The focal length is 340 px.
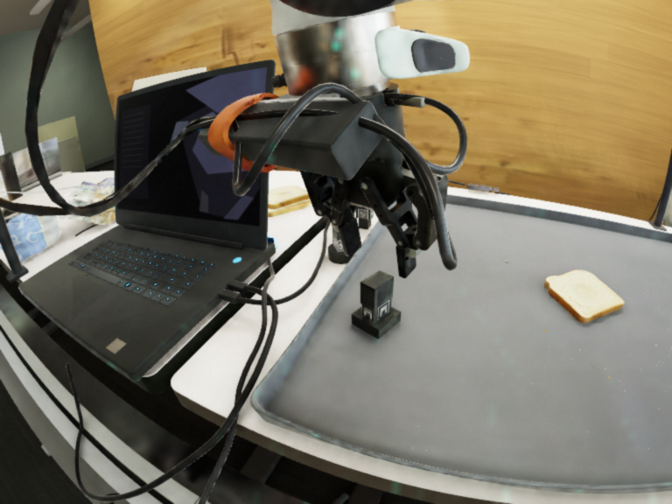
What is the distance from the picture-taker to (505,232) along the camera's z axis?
583 millimetres

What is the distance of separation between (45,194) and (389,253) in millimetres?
1556

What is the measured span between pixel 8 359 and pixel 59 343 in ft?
3.809

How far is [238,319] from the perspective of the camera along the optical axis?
0.400m

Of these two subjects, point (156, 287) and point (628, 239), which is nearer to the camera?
point (156, 287)

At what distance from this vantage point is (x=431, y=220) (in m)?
0.242

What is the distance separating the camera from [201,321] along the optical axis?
37.8 centimetres

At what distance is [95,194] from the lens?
67.4 cm

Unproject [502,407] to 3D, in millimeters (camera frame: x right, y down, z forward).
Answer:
(153, 143, 261)

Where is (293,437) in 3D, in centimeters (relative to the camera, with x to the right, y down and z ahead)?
(-3.6, 15.7, 25.6)

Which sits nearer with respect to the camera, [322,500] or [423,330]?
[423,330]

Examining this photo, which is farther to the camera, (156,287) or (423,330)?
(156,287)

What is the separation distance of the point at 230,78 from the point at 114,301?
1.184ft

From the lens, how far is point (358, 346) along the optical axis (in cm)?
35.0

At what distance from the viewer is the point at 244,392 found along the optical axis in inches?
10.92

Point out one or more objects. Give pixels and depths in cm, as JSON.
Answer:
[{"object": "black cable", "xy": [143, 490], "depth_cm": 23.0}]

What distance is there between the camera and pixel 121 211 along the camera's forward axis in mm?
605

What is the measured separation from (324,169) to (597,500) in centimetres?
32.0
